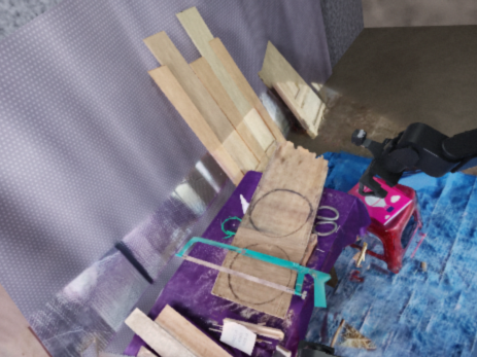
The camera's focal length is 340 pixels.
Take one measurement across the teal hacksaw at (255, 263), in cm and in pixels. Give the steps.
Actual size: about 8.6 cm
Endpoints: (250, 280), (259, 253)
Apparent size = sqrt((259 - 250)^2 + (280 - 253)^2) = 28 px
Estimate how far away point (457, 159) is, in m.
0.636
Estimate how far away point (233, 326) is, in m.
0.968
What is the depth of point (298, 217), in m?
1.089
